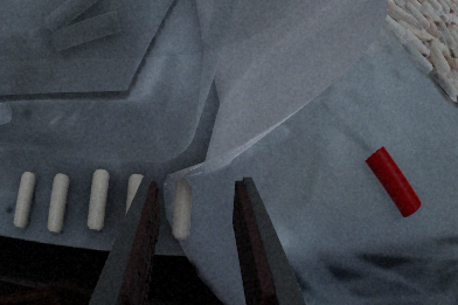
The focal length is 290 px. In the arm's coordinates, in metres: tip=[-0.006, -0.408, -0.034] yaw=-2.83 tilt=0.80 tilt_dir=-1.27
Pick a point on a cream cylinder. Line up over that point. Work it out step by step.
Cream cylinder: at (178, 220)
Where the gripper would land: (196, 219)
Gap right in the image ≈ -0.009 m
Gap up in the image ≈ -0.002 m
Image right, in the arm's axes = (cos(yaw), sin(yaw)) = (cos(-2.83), sin(-2.83)) = (-0.952, -0.307)
Image up, in the arm's axes = (-sin(yaw), cos(yaw)) = (0.307, -0.952)
Move = gap right × image right + gap up × image up = -0.009 × (-0.952, -0.307) + (-0.002) × (0.307, -0.952) = (0.008, 0.005) m
New position = tip + move = (-0.006, -0.408) + (0.008, 0.005) = (0.002, -0.403) m
Length of the move = √(0.008² + 0.005²) = 0.009 m
Lined up before the move (within 0.02 m)? 0.009 < 0.02, so yes
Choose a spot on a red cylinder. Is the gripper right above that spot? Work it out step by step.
Red cylinder: at (397, 181)
Where the gripper would land: (196, 219)
Gap right in the image ≈ 0.117 m
Gap up in the image ≈ 0.015 m
Image right, in the arm's axes = (cos(yaw), sin(yaw)) = (cos(-2.83), sin(-2.83)) = (-0.952, -0.307)
Image up, in the arm's axes = (-sin(yaw), cos(yaw)) = (0.307, -0.952)
Move = gap right × image right + gap up × image up = 0.117 × (-0.952, -0.307) + 0.015 × (0.307, -0.952) = (-0.107, -0.050) m
New position = tip + move = (-0.006, -0.408) + (-0.107, -0.050) = (-0.113, -0.458) m
Length of the move = √((-0.107)² + (-0.050)²) = 0.118 m
Lined up (within 0.02 m)? 0.118 ≥ 0.02, so no
